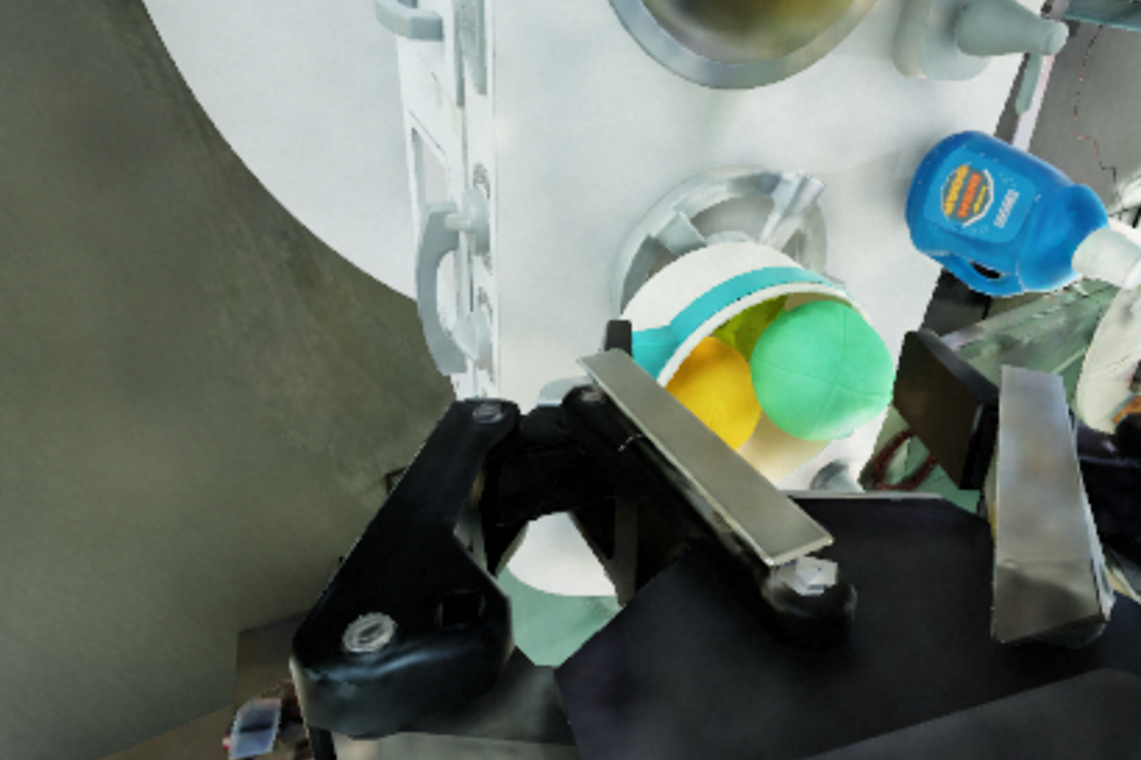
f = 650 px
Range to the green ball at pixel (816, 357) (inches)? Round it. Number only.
10
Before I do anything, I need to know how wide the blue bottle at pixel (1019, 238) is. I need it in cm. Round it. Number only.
10
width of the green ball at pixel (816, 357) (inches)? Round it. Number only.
2
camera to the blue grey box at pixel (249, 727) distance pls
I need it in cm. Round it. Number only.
160
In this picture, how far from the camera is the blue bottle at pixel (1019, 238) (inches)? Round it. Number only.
13
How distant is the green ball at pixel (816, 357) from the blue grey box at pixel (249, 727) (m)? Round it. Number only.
1.95
